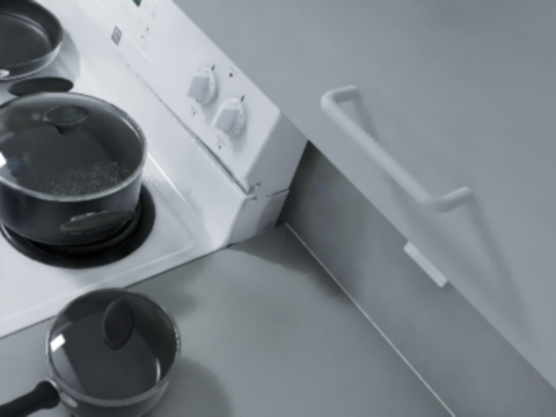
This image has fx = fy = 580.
farther from camera: the pot near (43,214) or the glass lid near (118,358)? Answer: The pot.
I wonder if the stove knob near (195,88) is further away from the camera than the surface at (280,52). True or false? Answer: True.
Please tell me the depth of the surface at (476,77) as seen from the camera. [inches] Answer: Approx. 11.8 inches.
Depth of the surface at (555,246) from the viewer, in inches? Answer: Approx. 11.6 inches.
Which is the closer of the two, the surface at (555,109) or the surface at (48,229)? Answer: The surface at (555,109).
how far away is the surface at (273,43) from the camera in this shot
[inches] Answer: Approx. 16.2 inches.
Depth of the surface at (410,86) from the viewer, in inches? Answer: Approx. 13.1 inches.
